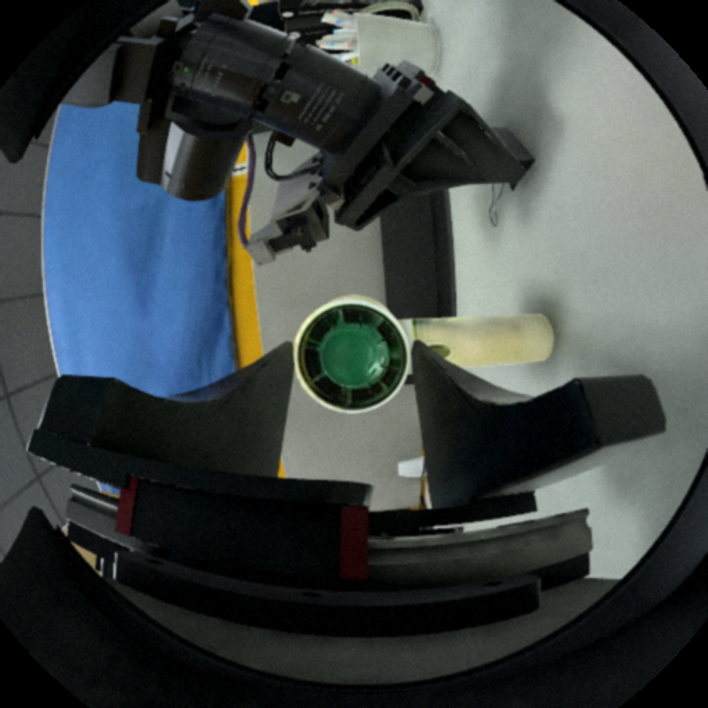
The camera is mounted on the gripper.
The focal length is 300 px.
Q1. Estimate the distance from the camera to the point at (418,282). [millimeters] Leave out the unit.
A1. 455

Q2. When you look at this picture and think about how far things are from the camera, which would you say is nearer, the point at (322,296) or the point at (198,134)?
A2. point at (198,134)

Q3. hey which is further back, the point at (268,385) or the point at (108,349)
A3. point at (108,349)

